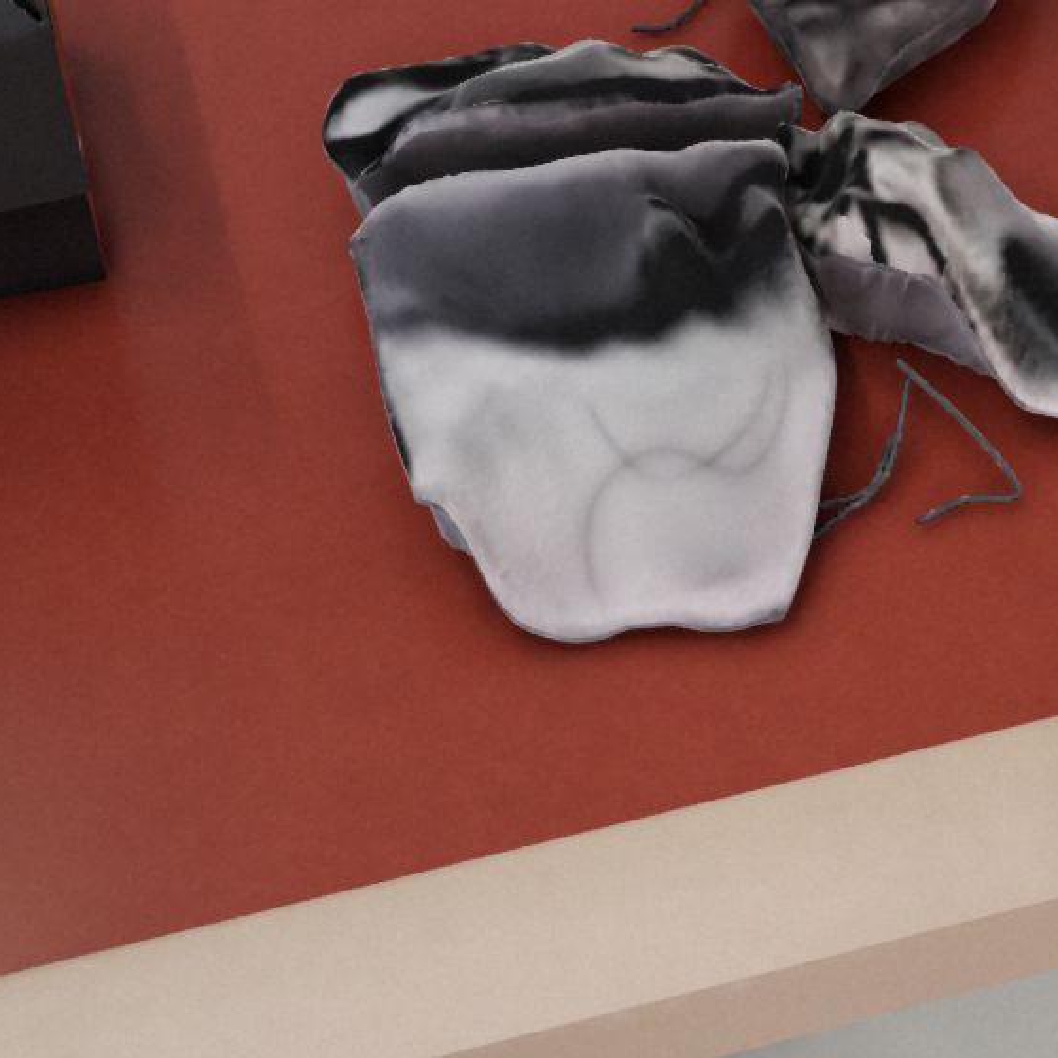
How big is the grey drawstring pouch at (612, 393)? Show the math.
Real size ≈ 13.5 cm
Opposite edges: (560, 159), (664, 626)
Size in the image = √((664 - 560)² + (626 - 159)²) = 478 px
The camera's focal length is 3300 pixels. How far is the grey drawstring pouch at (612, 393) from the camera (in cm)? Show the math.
Distance from the camera = focal length · real size / size in the image = 3300 · 13.5 / 478 = 93.2 cm
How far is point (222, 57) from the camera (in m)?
1.043
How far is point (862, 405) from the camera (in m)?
0.980
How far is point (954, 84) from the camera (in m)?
1.047
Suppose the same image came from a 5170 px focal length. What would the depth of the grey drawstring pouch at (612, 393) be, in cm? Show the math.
Distance from the camera = focal length · real size / size in the image = 5170 · 13.5 / 478 = 146.0 cm
